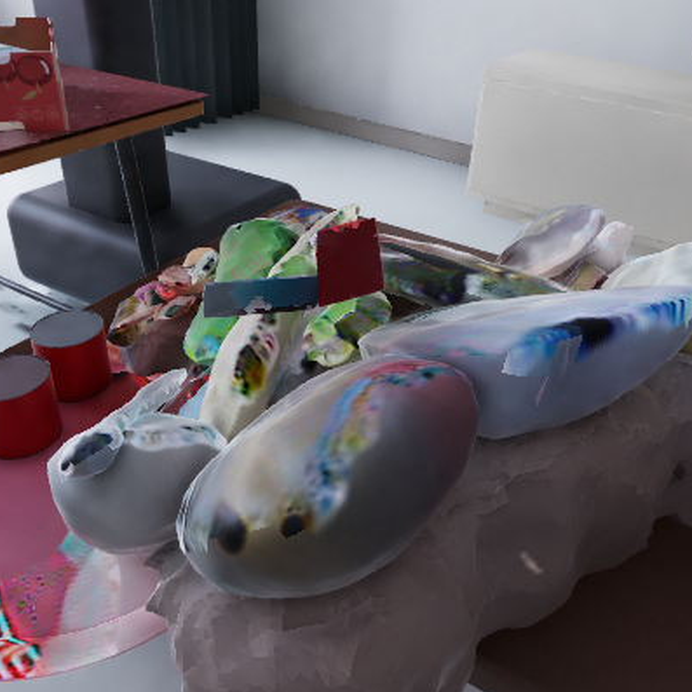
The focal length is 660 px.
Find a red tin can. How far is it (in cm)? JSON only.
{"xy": [20, 426], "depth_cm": 57.3}
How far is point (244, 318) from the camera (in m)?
0.57
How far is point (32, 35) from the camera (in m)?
0.94
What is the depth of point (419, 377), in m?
0.39
